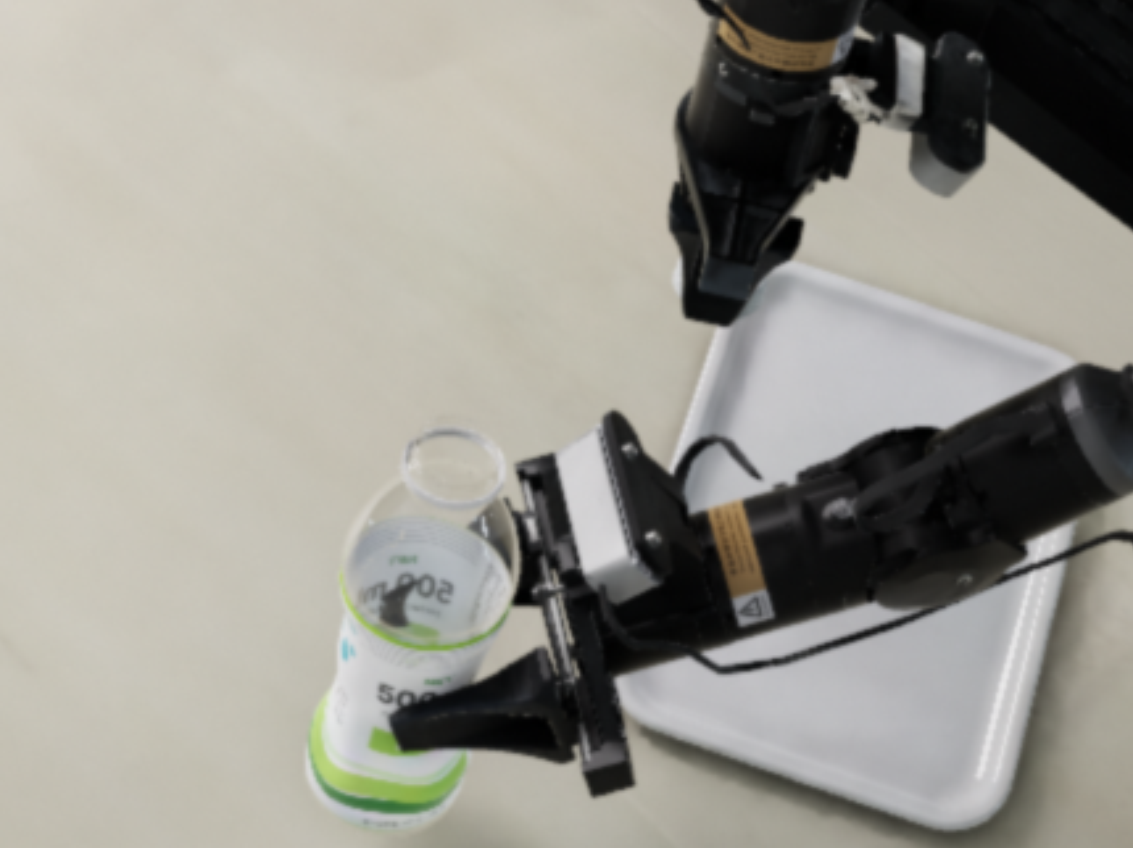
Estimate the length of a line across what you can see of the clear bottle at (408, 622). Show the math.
True span ~ 6.2 cm
Edges: (345, 607), (492, 644)
Apparent span = sqrt((492 - 345)**2 + (644 - 607)**2) = 152 px
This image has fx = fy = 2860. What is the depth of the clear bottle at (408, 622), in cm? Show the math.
Distance from the camera = focal length * true span / apparent span = 2860 * 6.2 / 152 = 116.7 cm
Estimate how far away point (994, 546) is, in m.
1.17
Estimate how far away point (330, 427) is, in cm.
138.6
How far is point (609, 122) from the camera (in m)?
1.50
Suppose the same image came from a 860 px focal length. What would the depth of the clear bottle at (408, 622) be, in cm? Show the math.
Distance from the camera = focal length * true span / apparent span = 860 * 6.2 / 152 = 35.1 cm
